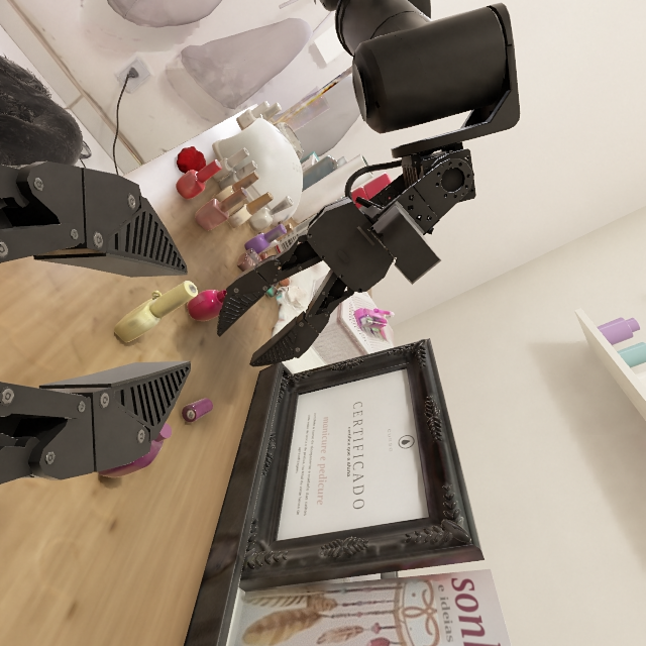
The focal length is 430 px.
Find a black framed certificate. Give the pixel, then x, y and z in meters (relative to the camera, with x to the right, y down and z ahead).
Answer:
[382,503], at (0.051, 0.157, 0.378)

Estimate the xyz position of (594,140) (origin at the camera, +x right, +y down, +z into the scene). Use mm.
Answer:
(974, -655, 1563)

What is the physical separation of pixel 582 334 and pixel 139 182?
4.445 ft

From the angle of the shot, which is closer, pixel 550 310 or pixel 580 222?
pixel 550 310

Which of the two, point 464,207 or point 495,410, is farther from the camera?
point 464,207

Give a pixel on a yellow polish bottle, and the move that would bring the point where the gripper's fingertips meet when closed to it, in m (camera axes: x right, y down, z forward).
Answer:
[133,330], offset (-0.093, 0.009, 0.183)

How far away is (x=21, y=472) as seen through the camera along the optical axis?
0.10m

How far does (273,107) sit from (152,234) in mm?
884

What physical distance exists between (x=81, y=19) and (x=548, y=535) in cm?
209.1

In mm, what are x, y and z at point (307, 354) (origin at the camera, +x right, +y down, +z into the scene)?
(-26, 52, 710)

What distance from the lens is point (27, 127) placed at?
4.027 feet

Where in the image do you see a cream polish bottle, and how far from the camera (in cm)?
(235, 221), 68.0 cm

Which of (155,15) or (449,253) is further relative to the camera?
(449,253)

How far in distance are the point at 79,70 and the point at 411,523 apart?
1.89 meters

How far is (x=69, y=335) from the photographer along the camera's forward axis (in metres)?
0.35

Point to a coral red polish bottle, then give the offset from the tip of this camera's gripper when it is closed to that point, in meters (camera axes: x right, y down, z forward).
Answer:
(183, 186), offset (-0.115, -0.184, 0.387)

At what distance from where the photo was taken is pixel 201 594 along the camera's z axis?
34.8cm

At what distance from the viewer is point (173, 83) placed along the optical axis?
1.57m

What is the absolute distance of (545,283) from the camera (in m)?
1.66

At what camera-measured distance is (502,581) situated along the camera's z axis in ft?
3.19

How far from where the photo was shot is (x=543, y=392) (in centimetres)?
129.2
